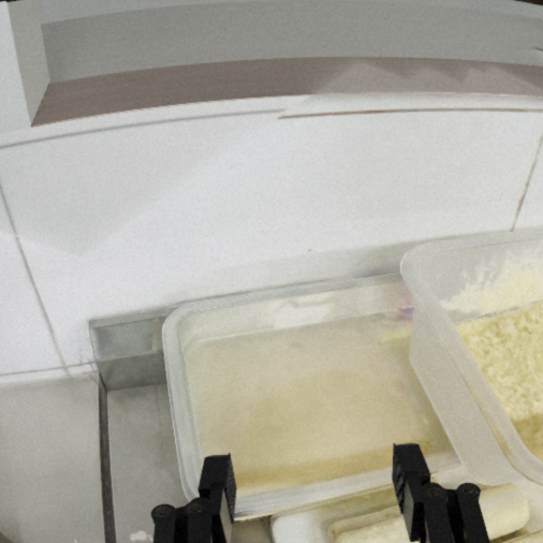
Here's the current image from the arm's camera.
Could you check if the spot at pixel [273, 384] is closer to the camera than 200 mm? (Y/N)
N
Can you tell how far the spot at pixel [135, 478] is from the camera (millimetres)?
539 mm
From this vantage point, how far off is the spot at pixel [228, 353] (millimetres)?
577 mm
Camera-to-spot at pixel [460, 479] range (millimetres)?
518 mm
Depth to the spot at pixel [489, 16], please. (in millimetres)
1040 mm
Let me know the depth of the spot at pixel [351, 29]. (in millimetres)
841 mm
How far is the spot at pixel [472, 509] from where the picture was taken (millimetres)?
133 mm
